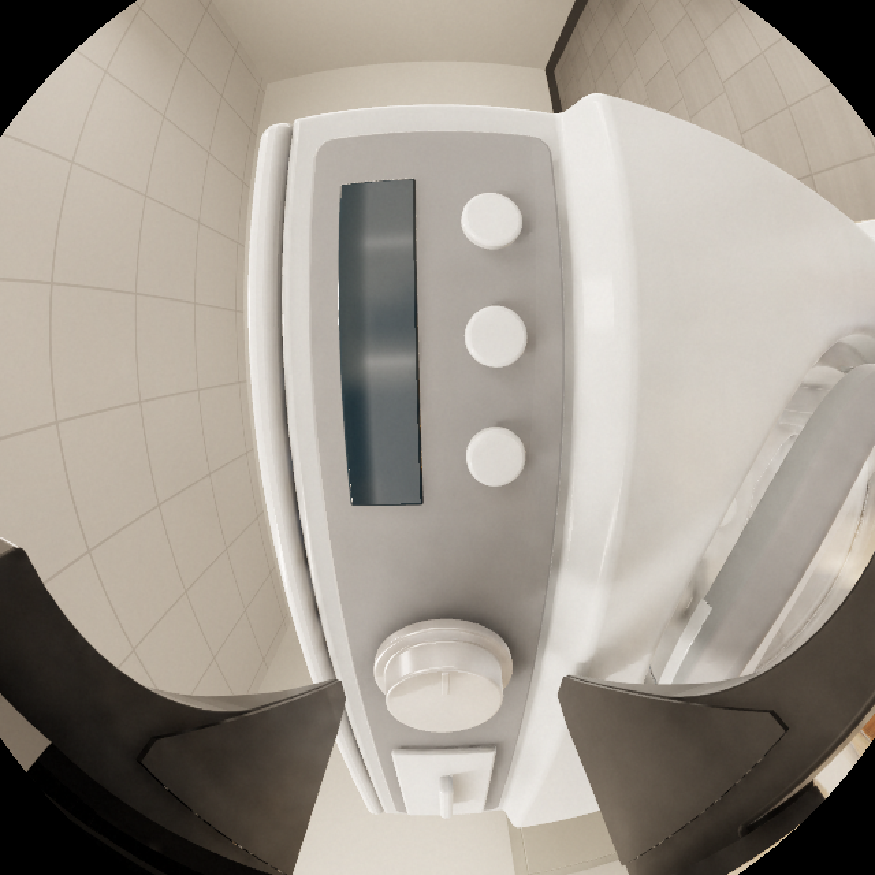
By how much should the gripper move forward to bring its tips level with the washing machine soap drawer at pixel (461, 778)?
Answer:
0.9 cm
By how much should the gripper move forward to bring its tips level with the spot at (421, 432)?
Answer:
1.3 cm
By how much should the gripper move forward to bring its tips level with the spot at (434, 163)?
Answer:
1.4 cm
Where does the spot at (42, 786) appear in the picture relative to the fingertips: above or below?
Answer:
below
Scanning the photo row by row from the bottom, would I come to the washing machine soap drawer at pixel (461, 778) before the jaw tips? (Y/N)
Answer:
Y
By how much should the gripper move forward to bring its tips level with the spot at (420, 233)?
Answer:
1.3 cm
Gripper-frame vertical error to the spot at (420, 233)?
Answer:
14.0 cm up
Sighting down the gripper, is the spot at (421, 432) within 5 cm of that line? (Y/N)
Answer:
N
